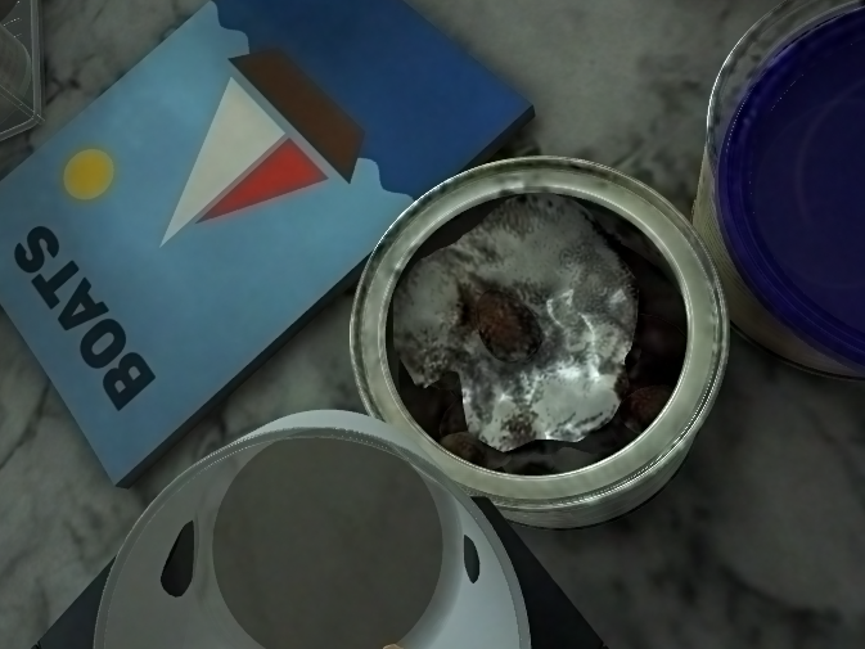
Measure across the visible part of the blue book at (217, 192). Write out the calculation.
Actual size: about 19.0 cm
Endpoints: (37, 358), (416, 11)
Apparent size = sqrt((416 - 37)^2 + (358 - 11)^2) = 514 px
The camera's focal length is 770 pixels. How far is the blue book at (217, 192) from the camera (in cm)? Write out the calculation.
Depth = focal length * actual size / apparent size = 770 * 19.0 / 514 = 28.5 cm
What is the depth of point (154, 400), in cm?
26.5
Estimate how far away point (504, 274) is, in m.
0.204
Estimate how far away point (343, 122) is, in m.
0.280
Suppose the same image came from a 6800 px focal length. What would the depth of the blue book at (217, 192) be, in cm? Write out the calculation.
Depth = focal length * actual size / apparent size = 6800 * 19.0 / 514 = 251.4 cm
